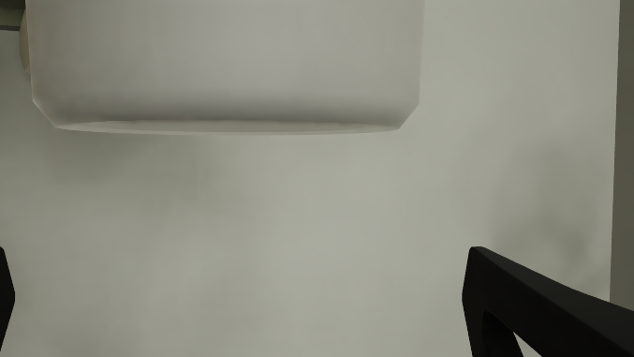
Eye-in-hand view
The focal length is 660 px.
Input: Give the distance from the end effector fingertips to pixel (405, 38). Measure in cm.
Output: ~6.0 centimetres
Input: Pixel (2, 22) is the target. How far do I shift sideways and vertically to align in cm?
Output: 11.3 centimetres to the left, 1.0 centimetres up
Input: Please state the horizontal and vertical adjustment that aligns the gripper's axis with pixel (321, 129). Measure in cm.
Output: 1.9 centimetres to the right, 1.8 centimetres up
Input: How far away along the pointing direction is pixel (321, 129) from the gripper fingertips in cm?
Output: ~3.6 centimetres
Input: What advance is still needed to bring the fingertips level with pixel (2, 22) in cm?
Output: ~16.9 centimetres
